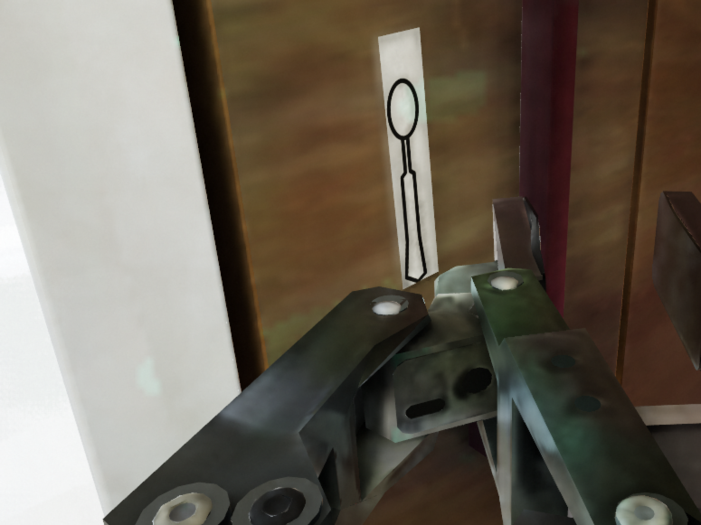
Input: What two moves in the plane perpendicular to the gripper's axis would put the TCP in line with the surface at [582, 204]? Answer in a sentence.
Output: To line the gripper up with the surface at [582, 204] in its own frame, it should move 1.7 cm to the right and 3.5 cm down.
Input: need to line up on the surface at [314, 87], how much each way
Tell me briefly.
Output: Roughly 6.1 cm to the left and 2.3 cm up.
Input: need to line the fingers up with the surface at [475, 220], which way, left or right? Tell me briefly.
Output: From what I can see, left.
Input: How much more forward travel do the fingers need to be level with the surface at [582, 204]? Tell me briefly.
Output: 10.0 cm.
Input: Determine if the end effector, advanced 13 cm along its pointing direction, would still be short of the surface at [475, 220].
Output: Nope.
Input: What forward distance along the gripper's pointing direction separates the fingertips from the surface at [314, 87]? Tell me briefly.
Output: Looks like 3.6 cm.
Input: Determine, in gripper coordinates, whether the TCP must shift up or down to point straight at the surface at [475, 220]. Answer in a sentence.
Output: In the tool frame, the vertical direction toward the surface at [475, 220] is down.
